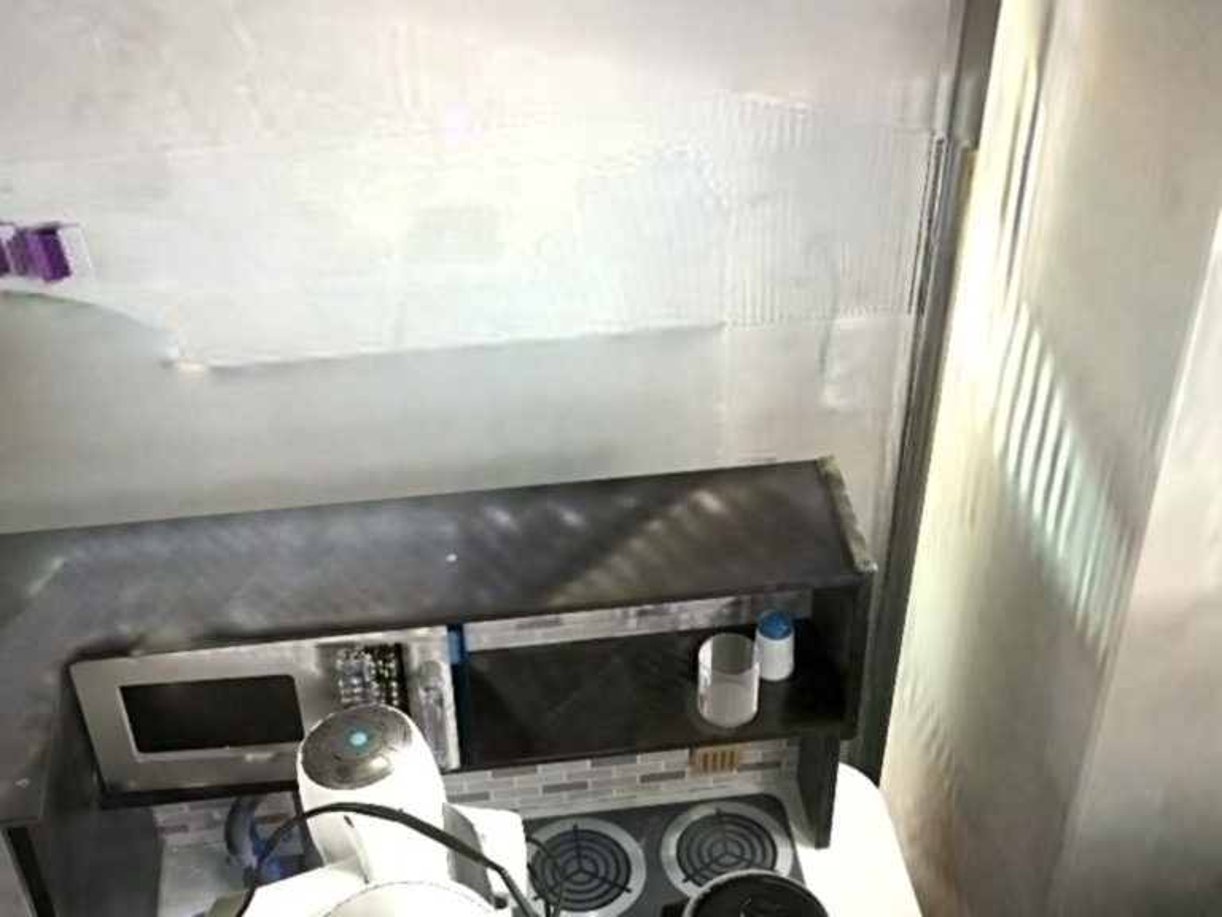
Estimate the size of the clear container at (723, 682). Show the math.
True span ~ 7.4 cm
Edges: (726, 727), (730, 633)
Span in pixels = sqrt((730 - 726)**2 + (727 - 633)**2) = 94 px
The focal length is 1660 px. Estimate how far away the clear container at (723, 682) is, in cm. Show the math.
Distance = focal length * true span / span in pixels = 1660 * 7.4 / 94 = 130.7 cm
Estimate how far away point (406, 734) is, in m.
1.011
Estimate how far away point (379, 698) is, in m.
1.242
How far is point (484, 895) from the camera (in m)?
0.988
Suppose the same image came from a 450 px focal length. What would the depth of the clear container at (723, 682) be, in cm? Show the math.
Distance = focal length * true span / span in pixels = 450 * 7.4 / 94 = 35.4 cm
